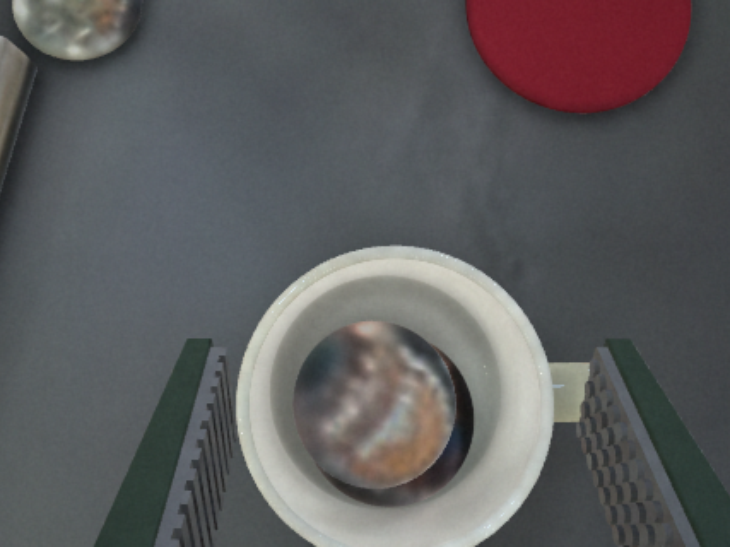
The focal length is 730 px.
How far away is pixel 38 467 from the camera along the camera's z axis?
0.27 meters

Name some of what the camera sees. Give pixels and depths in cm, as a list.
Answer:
- badge (390,387): 24.9 cm

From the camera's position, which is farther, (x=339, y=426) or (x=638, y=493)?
(x=339, y=426)

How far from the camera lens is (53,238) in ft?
0.91

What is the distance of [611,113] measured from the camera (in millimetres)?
284

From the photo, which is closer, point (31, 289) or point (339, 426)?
point (339, 426)

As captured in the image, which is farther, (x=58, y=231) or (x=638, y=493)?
(x=58, y=231)

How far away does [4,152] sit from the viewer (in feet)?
0.90

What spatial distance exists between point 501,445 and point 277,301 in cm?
9.6

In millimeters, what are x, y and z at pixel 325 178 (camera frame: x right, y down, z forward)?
(-15, -36, 280)

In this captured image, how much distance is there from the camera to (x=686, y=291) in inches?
10.83

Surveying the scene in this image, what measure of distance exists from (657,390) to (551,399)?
58 millimetres

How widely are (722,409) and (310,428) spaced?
0.15 m

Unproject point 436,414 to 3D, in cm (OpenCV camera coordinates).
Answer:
(2.5, 4.8, 25.0)

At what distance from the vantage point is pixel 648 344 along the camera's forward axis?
27.2 cm

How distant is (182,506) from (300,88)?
21.0 centimetres

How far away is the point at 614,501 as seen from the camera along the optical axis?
0.401ft

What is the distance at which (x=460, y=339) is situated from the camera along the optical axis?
26.7cm
